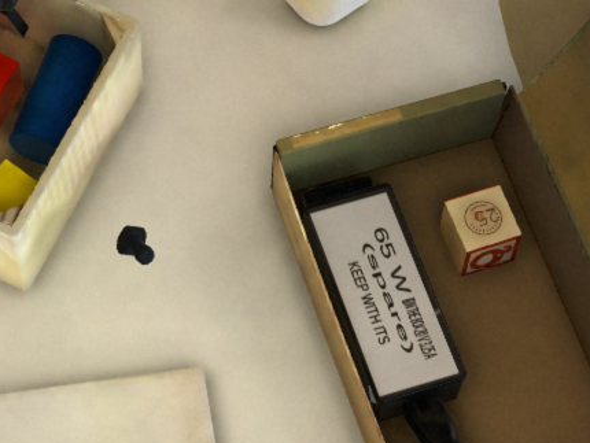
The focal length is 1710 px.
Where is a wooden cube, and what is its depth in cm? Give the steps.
Pixel: (486, 228)
Edges: (467, 193), (492, 267)
Size in pixels = √((492 - 467)² + (267 - 193)²) = 78 px
True size ≈ 4.0 cm
Depth = focal length · true size / size in pixels = 1710 · 4.0 / 78 = 87.7 cm
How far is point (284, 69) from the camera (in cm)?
89.4
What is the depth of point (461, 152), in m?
0.871
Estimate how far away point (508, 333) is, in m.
0.830
